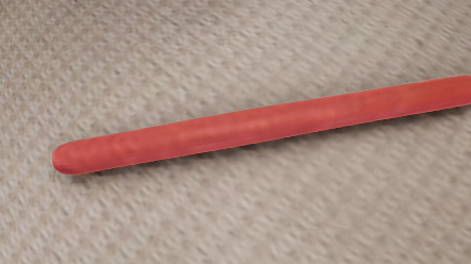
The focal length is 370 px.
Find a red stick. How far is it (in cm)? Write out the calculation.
Location: (164, 142)
Edges: (267, 105), (273, 139)
Size in pixels = √((273 - 267)² + (139 - 105)²) = 35 px
True size ≈ 1.4 cm
Depth = focal length · true size / size in pixels = 370 · 1.4 / 35 = 14.8 cm
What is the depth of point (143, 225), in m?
0.14
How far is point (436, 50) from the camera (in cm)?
17.8
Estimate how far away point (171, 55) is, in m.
0.18
